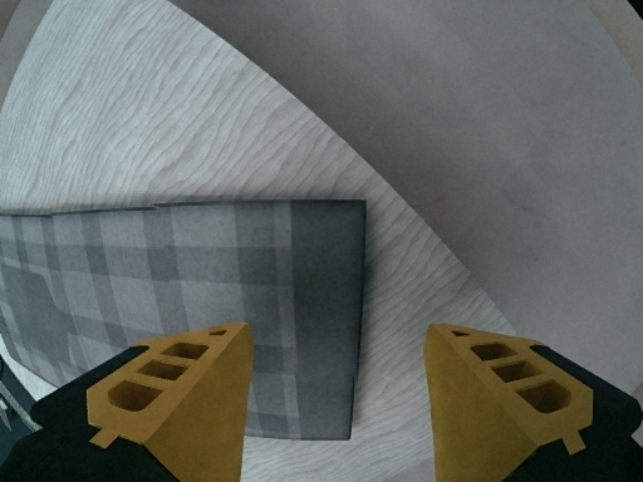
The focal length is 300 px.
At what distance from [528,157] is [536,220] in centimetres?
5.0

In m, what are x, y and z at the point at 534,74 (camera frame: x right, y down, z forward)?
(0.165, -0.129, 0.161)

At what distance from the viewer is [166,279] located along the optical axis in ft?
0.347

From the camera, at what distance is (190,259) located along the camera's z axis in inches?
4.04

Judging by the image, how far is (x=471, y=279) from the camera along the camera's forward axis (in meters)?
0.105

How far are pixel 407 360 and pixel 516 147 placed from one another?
17.4 cm

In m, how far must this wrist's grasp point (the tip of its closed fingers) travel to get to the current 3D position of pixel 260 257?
0.037

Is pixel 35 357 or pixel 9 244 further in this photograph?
pixel 35 357

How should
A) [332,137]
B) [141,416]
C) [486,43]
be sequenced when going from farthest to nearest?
[486,43] → [332,137] → [141,416]

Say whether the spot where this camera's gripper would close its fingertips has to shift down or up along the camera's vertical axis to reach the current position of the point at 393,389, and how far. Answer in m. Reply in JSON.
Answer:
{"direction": "down", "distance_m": 0.037}

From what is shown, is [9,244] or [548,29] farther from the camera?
[548,29]

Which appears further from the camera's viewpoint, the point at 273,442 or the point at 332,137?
the point at 273,442

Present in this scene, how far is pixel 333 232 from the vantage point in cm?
9.6

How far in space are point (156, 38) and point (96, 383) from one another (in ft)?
0.412

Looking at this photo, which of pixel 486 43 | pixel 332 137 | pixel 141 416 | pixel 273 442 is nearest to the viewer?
pixel 141 416

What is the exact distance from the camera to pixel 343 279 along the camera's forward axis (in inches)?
3.92

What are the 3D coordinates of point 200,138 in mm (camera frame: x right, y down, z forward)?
(-45, -38, 100)

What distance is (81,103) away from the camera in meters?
0.099

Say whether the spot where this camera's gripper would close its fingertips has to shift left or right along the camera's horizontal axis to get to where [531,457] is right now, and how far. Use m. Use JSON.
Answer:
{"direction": "right", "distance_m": 0.027}

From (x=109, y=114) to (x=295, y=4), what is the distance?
0.153m

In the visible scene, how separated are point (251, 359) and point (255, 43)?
0.202 meters

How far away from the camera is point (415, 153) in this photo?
188 millimetres

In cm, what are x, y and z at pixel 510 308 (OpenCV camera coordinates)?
(16.0, 5.7, 21.0)

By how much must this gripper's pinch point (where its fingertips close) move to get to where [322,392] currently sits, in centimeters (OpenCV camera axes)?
(-0.5, 3.3, 2.1)

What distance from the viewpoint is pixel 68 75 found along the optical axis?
9.5 centimetres

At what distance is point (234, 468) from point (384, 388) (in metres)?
0.079

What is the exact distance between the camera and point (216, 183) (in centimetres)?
10.4
